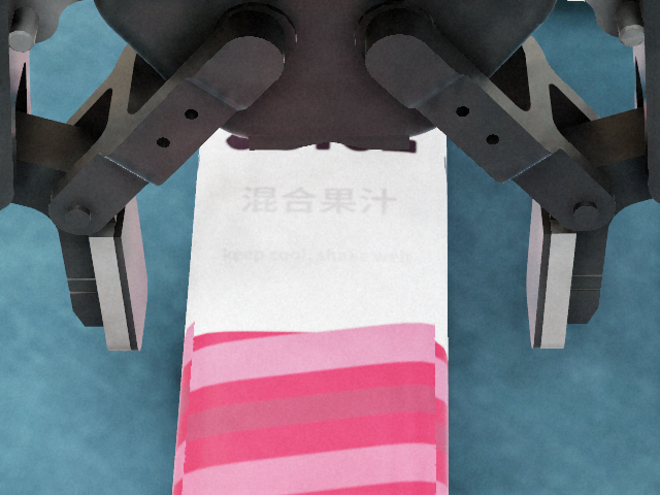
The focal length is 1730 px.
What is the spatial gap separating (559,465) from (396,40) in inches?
5.60

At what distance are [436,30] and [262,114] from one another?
0.038m

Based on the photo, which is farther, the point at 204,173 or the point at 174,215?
the point at 174,215

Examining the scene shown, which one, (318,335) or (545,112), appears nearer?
(545,112)

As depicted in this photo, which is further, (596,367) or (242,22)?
(596,367)

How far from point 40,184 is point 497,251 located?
135 millimetres

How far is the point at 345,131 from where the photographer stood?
32.9cm

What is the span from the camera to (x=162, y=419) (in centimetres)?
41.4

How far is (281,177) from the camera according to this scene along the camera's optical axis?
37.9cm

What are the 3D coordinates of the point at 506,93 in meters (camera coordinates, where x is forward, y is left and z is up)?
(0.336, -0.034, 0.030)

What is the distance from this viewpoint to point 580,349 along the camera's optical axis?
42.1 cm

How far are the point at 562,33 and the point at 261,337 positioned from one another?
6.06 inches

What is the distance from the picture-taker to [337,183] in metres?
0.378

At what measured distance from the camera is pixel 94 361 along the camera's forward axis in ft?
1.384

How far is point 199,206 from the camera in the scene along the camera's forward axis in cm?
38.1

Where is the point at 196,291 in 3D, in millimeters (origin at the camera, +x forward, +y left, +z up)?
(369, 29, -9)

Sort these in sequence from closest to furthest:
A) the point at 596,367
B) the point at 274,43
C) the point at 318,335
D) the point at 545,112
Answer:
the point at 274,43
the point at 545,112
the point at 318,335
the point at 596,367

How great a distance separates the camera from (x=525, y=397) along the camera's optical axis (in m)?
0.415

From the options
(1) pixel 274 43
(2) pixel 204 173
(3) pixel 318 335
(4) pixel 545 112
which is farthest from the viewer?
(2) pixel 204 173

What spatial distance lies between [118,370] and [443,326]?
94mm

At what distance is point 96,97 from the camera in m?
0.349

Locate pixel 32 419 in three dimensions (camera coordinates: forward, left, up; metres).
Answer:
(0.414, 0.071, -0.041)

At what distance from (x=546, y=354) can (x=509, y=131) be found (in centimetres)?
11.3
